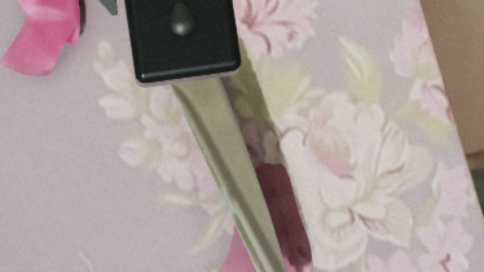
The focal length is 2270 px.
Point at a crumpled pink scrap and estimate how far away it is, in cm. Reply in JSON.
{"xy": [52, 12], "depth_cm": 104.9}
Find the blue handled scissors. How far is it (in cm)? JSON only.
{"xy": [216, 110], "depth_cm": 100.5}
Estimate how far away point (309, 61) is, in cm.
104.9
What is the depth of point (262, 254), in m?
0.989
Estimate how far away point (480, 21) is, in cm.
204.4
